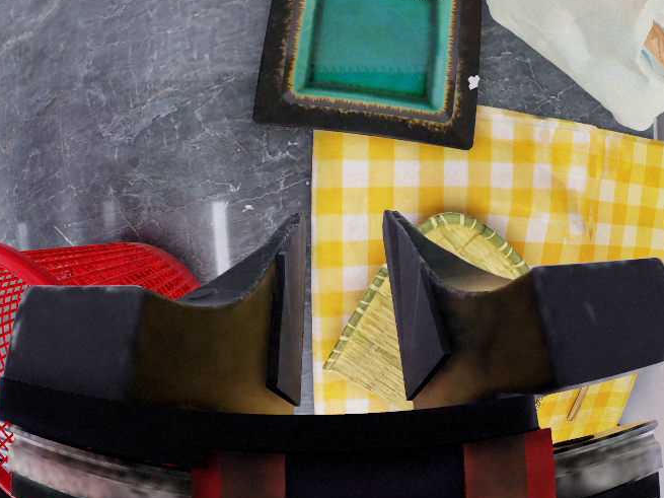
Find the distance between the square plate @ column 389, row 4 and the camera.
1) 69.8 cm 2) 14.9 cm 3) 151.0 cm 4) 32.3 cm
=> 4)
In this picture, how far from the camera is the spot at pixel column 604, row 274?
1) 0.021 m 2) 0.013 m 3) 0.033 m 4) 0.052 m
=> 3)
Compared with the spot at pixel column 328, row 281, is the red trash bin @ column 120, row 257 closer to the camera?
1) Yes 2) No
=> 1)
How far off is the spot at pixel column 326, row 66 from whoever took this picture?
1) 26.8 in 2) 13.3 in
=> 2)
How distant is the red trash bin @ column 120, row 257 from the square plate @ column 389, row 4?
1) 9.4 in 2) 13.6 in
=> 2)
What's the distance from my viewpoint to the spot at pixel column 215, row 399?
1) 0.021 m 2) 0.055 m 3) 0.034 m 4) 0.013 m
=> 2)
